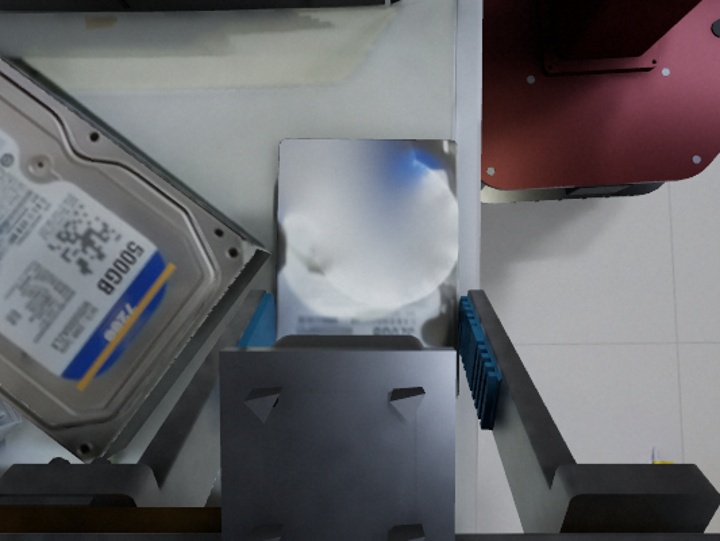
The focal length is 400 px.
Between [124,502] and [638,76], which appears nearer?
[124,502]

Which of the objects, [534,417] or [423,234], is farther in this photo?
[423,234]

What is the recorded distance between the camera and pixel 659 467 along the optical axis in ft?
0.232

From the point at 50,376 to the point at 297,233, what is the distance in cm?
10.9

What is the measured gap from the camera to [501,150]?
0.595 m

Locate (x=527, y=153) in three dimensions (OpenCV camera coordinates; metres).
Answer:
(0.254, -0.177, 0.593)

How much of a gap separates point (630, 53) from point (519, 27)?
0.166 m

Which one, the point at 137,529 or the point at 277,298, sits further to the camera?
the point at 277,298

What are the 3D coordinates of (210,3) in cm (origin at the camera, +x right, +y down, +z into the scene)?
(-6.6, -11.8, 18.1)

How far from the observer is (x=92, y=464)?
0.077m

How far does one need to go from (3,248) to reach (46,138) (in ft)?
0.150

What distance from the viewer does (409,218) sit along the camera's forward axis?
153mm

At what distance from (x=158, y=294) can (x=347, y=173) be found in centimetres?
8.6

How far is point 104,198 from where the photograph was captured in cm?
16.2

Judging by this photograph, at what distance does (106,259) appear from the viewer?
6.30 inches

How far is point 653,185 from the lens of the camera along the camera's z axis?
0.672 m

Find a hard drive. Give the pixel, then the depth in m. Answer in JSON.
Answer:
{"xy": [85, 340], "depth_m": 0.159}

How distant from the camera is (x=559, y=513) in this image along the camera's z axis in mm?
72
